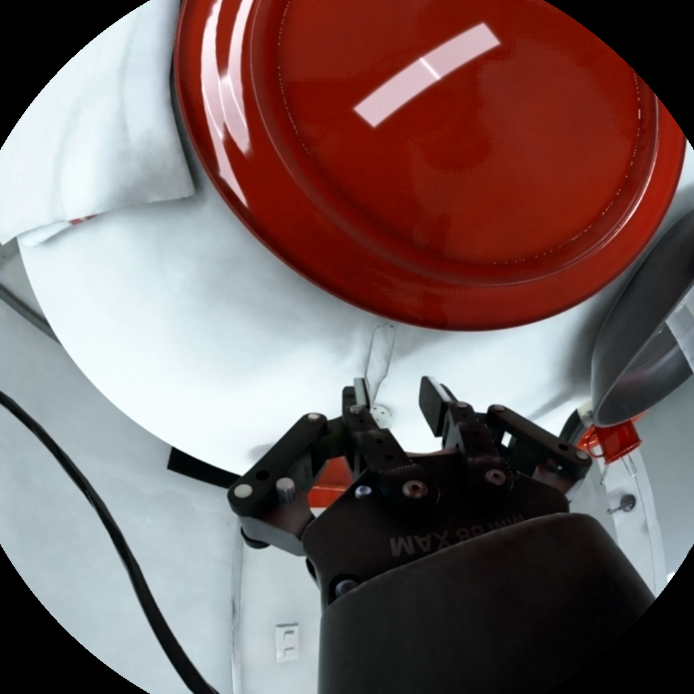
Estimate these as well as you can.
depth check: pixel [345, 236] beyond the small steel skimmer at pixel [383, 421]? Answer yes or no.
no
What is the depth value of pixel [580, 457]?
approx. 7.2 centimetres
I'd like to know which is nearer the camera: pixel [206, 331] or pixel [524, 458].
pixel [524, 458]
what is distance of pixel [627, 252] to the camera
approx. 9.7 centimetres
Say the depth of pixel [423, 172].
approx. 9.9 centimetres
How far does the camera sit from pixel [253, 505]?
approx. 6.6 centimetres
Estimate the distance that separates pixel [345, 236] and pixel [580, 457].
approx. 13.3 centimetres
